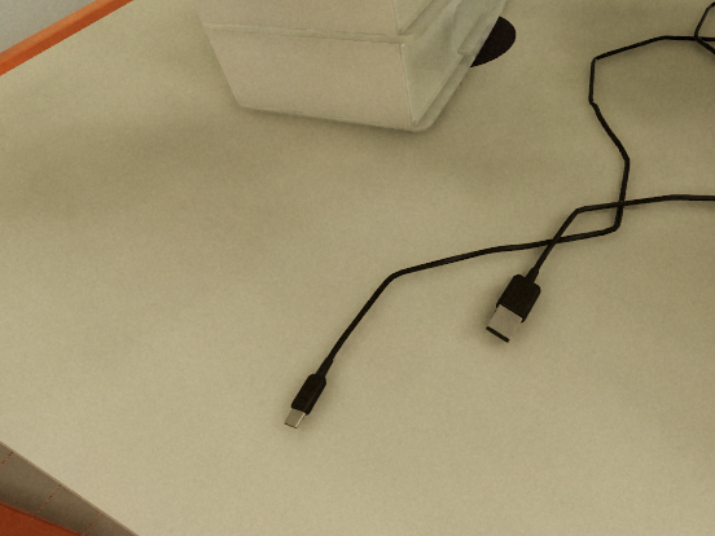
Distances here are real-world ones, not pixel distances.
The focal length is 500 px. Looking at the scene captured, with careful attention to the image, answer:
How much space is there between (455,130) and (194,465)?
242mm

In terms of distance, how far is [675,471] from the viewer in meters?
0.175

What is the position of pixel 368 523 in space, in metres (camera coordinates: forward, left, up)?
(0.191, -0.006, -0.092)

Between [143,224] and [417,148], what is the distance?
0.181 metres

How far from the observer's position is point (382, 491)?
197mm

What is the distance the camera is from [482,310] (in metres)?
0.235

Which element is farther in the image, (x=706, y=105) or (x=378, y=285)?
(x=706, y=105)

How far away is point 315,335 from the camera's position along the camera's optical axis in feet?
0.813

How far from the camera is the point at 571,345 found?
213 mm

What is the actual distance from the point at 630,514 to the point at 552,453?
0.102ft

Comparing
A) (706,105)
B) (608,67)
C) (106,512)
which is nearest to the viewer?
(106,512)

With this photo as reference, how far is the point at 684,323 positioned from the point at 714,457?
0.057 meters

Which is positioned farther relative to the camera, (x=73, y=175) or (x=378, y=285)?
(x=73, y=175)

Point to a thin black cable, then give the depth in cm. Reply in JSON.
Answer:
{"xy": [529, 293], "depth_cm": 22.5}

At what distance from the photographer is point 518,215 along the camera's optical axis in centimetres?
26.6

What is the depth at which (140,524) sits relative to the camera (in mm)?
213

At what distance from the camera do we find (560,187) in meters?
0.272

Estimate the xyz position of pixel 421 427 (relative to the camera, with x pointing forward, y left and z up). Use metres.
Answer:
(0.208, -0.028, -0.064)
